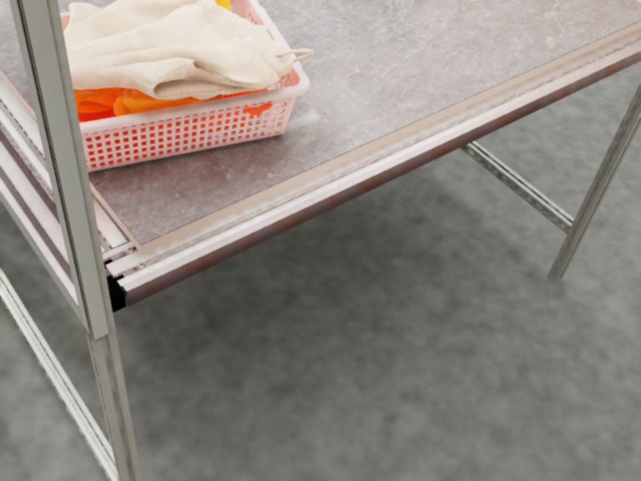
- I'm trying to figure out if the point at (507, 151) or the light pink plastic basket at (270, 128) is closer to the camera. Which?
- The light pink plastic basket at (270, 128).
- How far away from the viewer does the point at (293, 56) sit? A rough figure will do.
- 106 cm.
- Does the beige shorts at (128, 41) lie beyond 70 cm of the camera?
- Yes.
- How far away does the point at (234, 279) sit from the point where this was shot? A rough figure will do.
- 192 cm.
